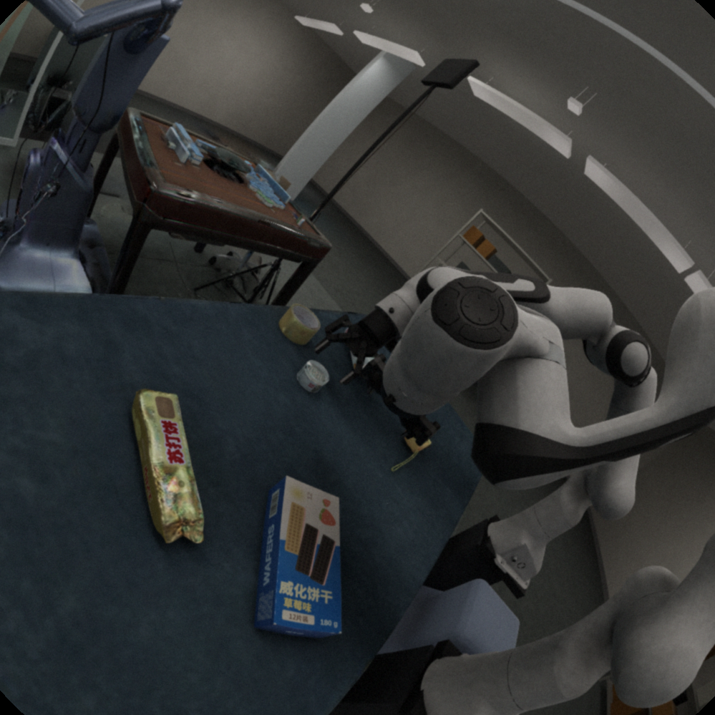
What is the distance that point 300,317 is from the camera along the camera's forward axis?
85.5 centimetres

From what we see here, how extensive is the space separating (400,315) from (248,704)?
700 millimetres

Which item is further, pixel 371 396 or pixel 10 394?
pixel 371 396

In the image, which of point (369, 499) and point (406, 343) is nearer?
point (406, 343)

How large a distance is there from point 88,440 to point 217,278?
204.9 centimetres

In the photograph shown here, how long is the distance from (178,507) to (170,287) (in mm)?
1784

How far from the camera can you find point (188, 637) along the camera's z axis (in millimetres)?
242

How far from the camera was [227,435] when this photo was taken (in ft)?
1.600

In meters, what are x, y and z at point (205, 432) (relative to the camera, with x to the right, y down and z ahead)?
(-0.227, 0.112, 0.460)

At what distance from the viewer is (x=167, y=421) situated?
0.371 metres

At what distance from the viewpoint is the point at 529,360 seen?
0.279 meters

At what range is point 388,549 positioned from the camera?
21.34 inches

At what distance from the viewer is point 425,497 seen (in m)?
0.733

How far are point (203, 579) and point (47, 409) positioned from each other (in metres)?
0.282

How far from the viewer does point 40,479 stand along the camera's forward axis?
0.777 feet

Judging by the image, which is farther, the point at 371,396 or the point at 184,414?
the point at 371,396

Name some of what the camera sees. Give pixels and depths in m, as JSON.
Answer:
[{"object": "cookie box", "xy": [305, 555], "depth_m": 0.374}, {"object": "snack package", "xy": [158, 466], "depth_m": 0.325}]

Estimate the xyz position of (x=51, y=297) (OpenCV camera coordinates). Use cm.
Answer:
(-48.5, -9.5, 37.4)
